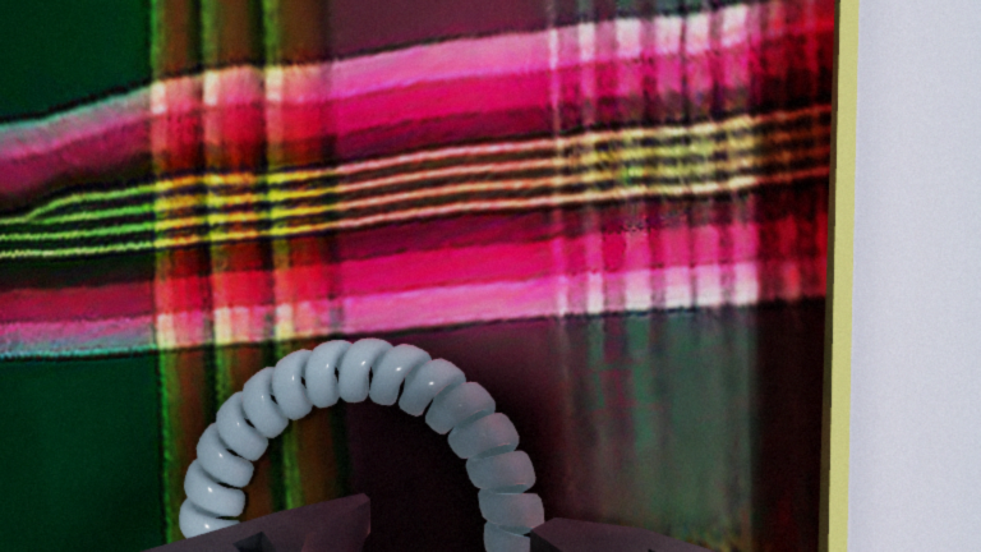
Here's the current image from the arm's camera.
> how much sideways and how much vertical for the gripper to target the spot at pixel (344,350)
0.015m to the left and 0.014m up in the tool frame.
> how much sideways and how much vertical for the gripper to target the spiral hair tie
0.000m to the right and 0.010m up in the tool frame.
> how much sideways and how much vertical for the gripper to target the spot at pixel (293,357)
0.022m to the left and 0.013m up in the tool frame.
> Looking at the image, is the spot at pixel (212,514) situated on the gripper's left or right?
Left, no doubt.
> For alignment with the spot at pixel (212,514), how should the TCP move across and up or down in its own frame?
The sideways and vertical offset from the gripper's axis to the spot at pixel (212,514) is 0.035m to the left and 0.012m down.
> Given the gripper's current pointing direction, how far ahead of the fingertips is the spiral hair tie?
0.035m.
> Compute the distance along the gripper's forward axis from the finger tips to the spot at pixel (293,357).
I'd say 0.038m.
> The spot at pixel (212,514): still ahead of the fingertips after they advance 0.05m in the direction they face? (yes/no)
no
